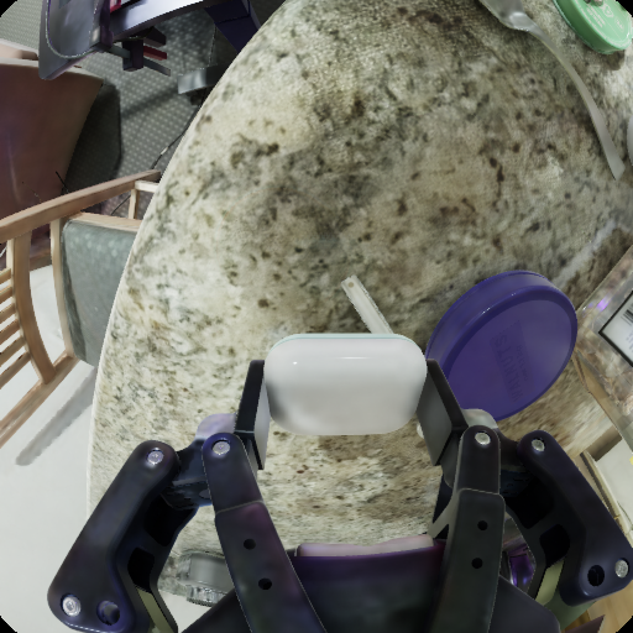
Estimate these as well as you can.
The distance from the camera to the wooden chair at (87, 297) exceeds that to the white plastic spoon at (350, 288) by 0.36 m.
The wooden chair at (87, 297) lies at a distance from the white plastic spoon at (350, 288) of about 0.63 m.
The nearer to the camera, of the spot at pixel (369, 466) and the small white case at (349, 403), is the small white case at (349, 403).
As the crow flies, the metal spoon at (617, 163) to the small white case at (349, 403) is 0.23 m.
In this image, the depth of the spot at pixel (333, 114) is roughly 0.11 m.
The camera sees the metal spoon at (617, 163) at a depth of 0.11 m.
Taking depth into account, the spot at pixel (535, 120) and the spot at pixel (369, 466) are 0.29 m apart.
